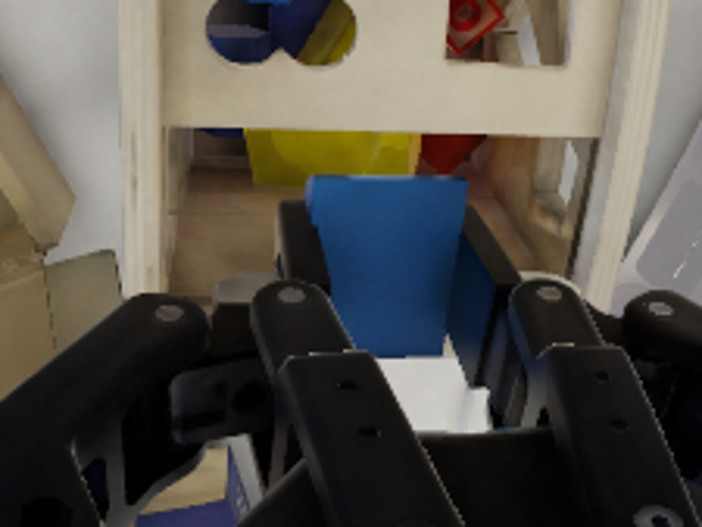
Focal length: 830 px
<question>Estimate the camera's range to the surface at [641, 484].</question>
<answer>The surface at [641, 484] sits about 8.5 cm away.</answer>
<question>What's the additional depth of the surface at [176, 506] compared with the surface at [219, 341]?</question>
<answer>Estimated 26.9 cm.</answer>
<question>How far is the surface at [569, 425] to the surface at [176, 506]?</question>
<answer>Just about 32.9 cm.</answer>
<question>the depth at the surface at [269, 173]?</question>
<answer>Approximately 30.9 cm.</answer>
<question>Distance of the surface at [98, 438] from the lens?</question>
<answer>Approximately 9.7 cm.</answer>
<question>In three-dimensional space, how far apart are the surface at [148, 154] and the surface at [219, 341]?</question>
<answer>They're about 9.2 cm apart.</answer>
